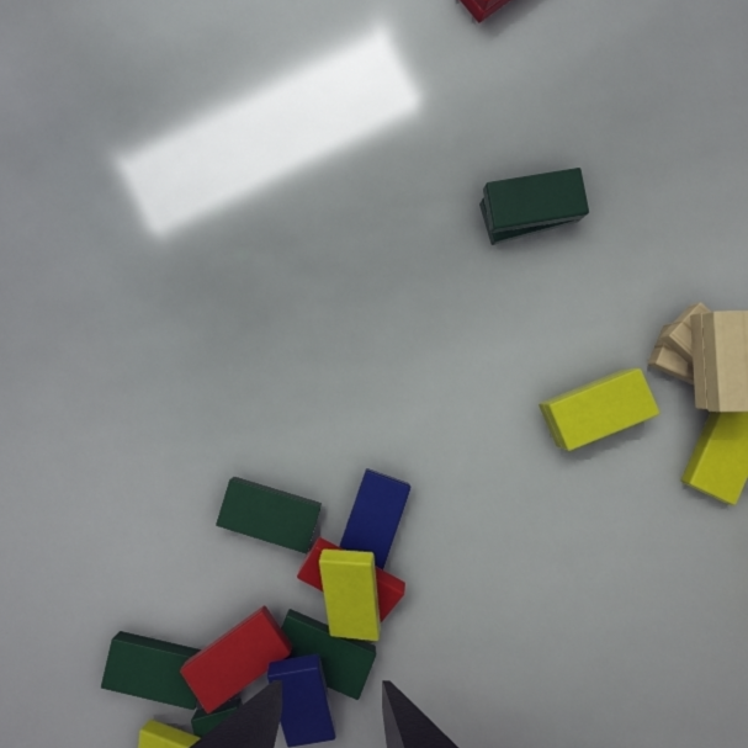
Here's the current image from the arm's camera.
left/right shift for the green domino brick at pixel (261, 523)	Left 3.3 centimetres
fingertip-to-yellow domino brick at pixel (610, 406) lateral offset	Right 11.5 centimetres
the blue domino brick at pixel (314, 721) L-R distance from jaws	Left 0.9 centimetres
axial distance tip to the surface at (339, 329)	5.9 centimetres
wrist-cam TCP alignment to the surface at (339, 329)	Right 0.0 centimetres, up 12.6 centimetres
